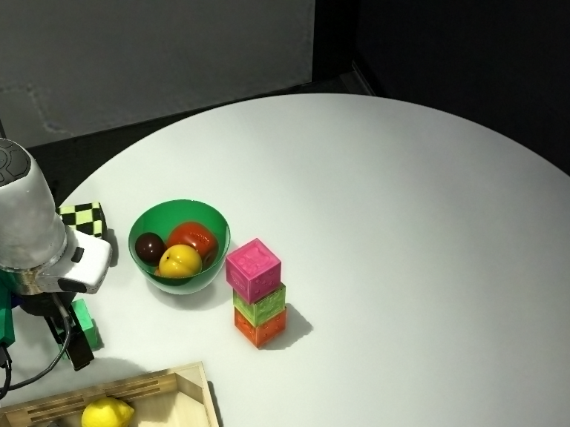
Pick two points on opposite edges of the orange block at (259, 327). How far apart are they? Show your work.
Real size ≈ 7.2 cm
Edge pixels: (236, 327), (285, 327)
Size in the image = 285 - 236 = 49 px
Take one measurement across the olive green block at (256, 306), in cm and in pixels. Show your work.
Real size ≈ 6.9 cm
Edge pixels: (237, 309), (284, 302)
Size in the image = √((284 - 237)² + (309 - 302)²) = 48 px
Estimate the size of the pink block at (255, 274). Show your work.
Real size ≈ 7.5 cm
Edge pixels: (239, 247), (267, 293)
Size in the image = √((267 - 239)² + (293 - 247)²) = 54 px
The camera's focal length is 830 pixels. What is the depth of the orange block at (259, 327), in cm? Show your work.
Distance from the camera = focal length · real size / size in the image = 830 · 7.2 / 49 = 122.0 cm
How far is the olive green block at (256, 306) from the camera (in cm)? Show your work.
Distance from the camera = focal length · real size / size in the image = 830 · 6.9 / 48 = 119.3 cm
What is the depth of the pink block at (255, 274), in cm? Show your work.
Distance from the camera = focal length · real size / size in the image = 830 · 7.5 / 54 = 115.3 cm
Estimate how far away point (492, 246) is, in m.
1.322
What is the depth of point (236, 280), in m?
1.114
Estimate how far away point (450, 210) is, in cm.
137.2
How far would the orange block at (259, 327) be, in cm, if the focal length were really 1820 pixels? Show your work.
Distance from the camera = focal length · real size / size in the image = 1820 · 7.2 / 49 = 267.4 cm
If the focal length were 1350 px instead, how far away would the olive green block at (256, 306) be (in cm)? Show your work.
Distance from the camera = focal length · real size / size in the image = 1350 · 6.9 / 48 = 194.1 cm
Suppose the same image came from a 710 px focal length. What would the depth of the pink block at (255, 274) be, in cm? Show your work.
Distance from the camera = focal length · real size / size in the image = 710 · 7.5 / 54 = 98.6 cm
